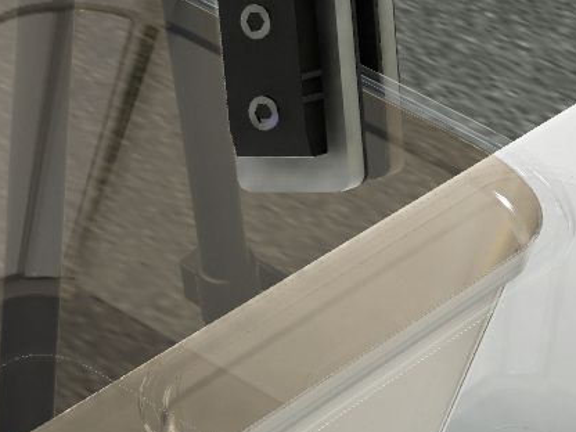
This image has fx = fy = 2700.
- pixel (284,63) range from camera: 17 inches
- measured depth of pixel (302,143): 17 inches
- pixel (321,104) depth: 17 inches
